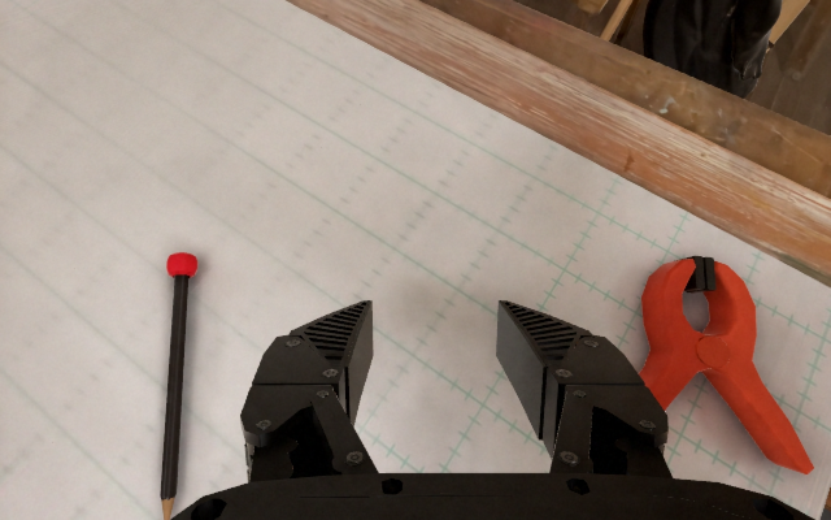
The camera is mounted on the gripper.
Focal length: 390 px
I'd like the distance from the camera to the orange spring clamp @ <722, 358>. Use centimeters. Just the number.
21.4

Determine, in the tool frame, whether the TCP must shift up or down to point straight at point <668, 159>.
up

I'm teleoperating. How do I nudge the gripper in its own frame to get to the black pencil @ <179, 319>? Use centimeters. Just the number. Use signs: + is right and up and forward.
[-15.0, -1.3, 4.6]

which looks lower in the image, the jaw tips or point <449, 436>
point <449, 436>

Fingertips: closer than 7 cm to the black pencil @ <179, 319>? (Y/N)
N

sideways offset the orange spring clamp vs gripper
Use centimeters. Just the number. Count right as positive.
15.7

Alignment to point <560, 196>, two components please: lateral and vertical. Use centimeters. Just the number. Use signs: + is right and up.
[9.0, 5.7]

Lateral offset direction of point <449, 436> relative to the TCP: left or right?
right

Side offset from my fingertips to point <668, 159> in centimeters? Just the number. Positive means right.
17.5

